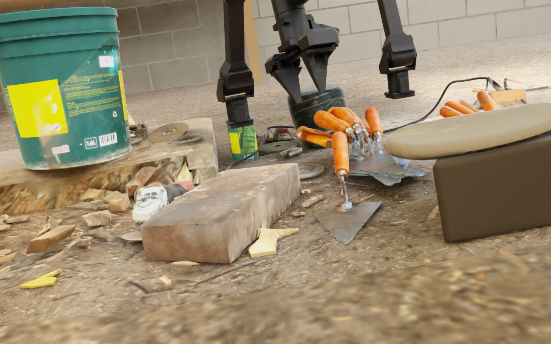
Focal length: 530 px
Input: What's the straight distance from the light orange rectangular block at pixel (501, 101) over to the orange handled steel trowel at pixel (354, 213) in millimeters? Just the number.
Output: 937
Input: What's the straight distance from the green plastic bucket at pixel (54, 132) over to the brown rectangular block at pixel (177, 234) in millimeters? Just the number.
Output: 530
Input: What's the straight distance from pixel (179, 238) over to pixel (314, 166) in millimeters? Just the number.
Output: 504
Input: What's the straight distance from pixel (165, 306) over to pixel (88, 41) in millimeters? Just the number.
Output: 715
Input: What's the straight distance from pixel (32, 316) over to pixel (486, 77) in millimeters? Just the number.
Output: 1434
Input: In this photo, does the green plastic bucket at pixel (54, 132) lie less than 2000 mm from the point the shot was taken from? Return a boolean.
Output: true
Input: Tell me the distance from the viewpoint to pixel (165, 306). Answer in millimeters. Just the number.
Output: 725
